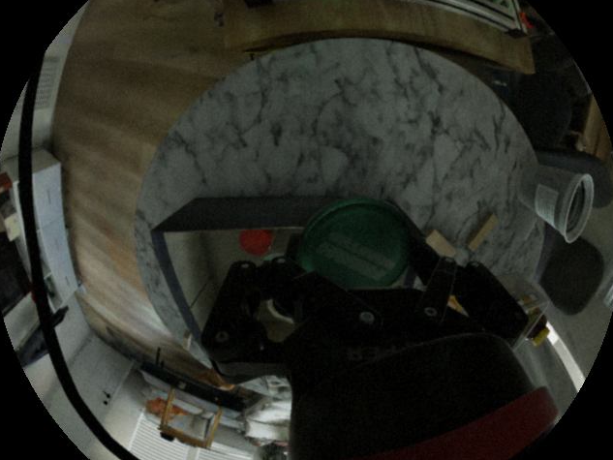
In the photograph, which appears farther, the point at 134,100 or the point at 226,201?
the point at 134,100

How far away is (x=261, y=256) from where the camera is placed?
352 mm

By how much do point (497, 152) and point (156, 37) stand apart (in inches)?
61.78

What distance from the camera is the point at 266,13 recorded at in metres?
0.205

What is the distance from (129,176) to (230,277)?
150.9cm

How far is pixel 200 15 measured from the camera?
0.642 metres

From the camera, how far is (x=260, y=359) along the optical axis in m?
0.066

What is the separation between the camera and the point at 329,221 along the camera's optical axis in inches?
5.67

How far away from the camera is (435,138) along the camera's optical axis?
0.255 meters

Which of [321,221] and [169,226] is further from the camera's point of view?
[169,226]

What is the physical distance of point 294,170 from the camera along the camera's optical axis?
11.43 inches

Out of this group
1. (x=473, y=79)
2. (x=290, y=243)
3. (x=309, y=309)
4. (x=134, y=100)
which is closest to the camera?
(x=309, y=309)

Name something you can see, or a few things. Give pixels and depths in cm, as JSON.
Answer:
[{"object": "large plastic tub", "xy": [536, 193], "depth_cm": 21.5}, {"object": "wooden block", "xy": [477, 236], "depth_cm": 30.2}]

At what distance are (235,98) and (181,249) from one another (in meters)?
0.224

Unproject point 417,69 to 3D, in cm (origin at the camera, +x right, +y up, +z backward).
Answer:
(15.2, 21.9, -21.3)

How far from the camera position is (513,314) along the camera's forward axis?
2.41 inches

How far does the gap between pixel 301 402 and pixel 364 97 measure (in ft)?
0.991

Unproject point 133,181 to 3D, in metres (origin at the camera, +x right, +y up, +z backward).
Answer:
(-1.114, 0.310, -1.069)
